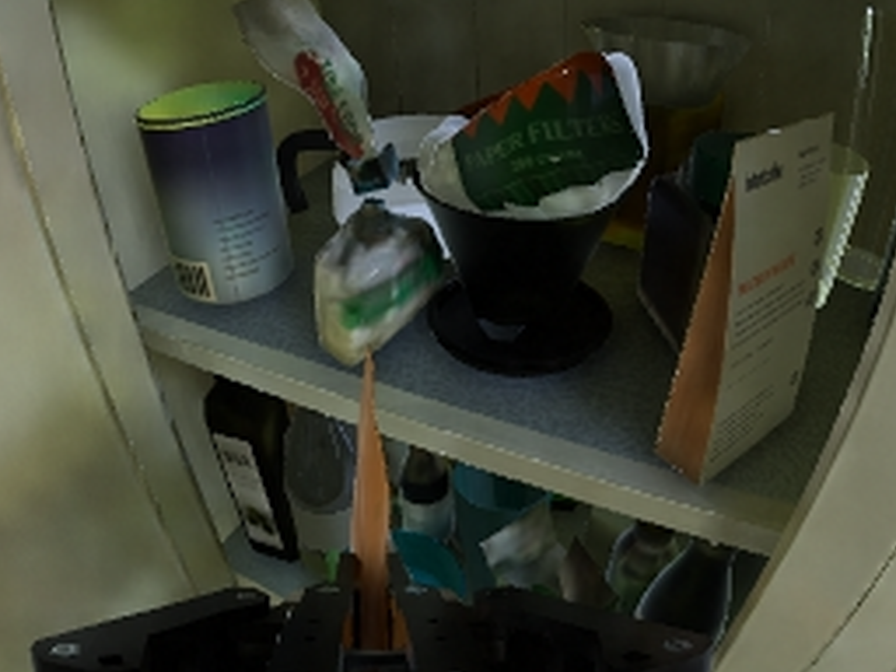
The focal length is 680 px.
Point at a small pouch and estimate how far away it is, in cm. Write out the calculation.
Location: (393, 274)
Edge pixels: (318, 328), (426, 220)
Apparent span = sqrt((426 - 318)^2 + (328 - 220)^2) = 153 px
Real span ≈ 8.8 cm
Depth = focal length * real span / apparent span = 680 * 8.8 / 153 = 39.1 cm
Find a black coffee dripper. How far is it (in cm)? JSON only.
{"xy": [509, 285], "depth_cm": 36.0}
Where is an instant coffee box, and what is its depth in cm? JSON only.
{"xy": [785, 225], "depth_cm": 23.8}
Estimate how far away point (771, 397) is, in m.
0.284
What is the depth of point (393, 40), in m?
0.577
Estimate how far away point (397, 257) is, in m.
0.370
